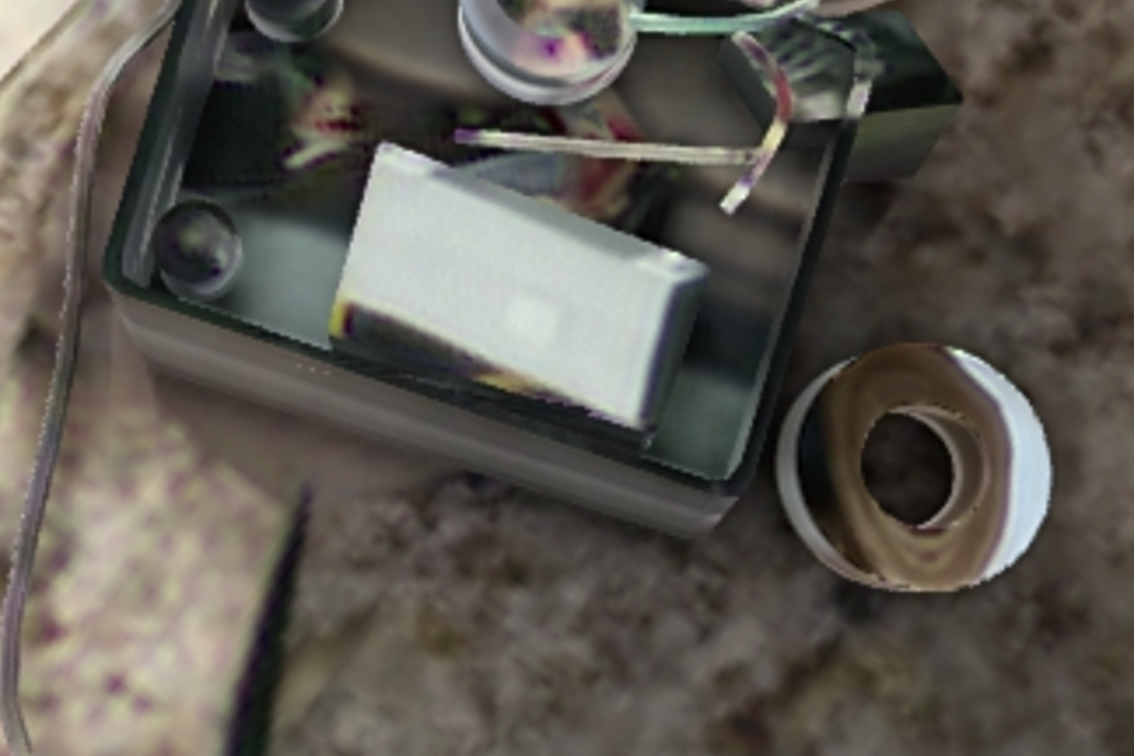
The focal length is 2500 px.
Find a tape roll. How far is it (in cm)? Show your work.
Pixel: (831, 519)
Edge pixels: (773, 467), (1050, 467)
Span in pixels = 1050 - 773 = 277 px
Actual span ≈ 5.8 cm
Distance from the camera = focal length · actual span / span in pixels = 2500 · 5.8 / 277 = 52.3 cm
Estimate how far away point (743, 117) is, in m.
0.547
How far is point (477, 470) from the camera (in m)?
0.557
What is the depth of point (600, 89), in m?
0.550
